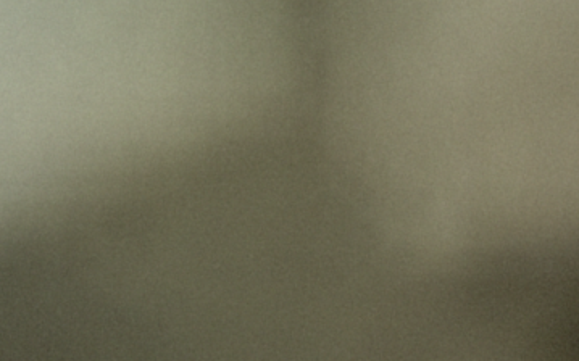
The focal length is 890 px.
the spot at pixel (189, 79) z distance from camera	7 cm
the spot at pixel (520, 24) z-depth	7 cm
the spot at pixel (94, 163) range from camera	7 cm
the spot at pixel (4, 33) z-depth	7 cm
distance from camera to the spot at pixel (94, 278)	7 cm
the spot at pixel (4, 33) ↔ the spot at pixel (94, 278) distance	2 cm
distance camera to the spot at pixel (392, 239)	7 cm
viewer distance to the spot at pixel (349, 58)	7 cm
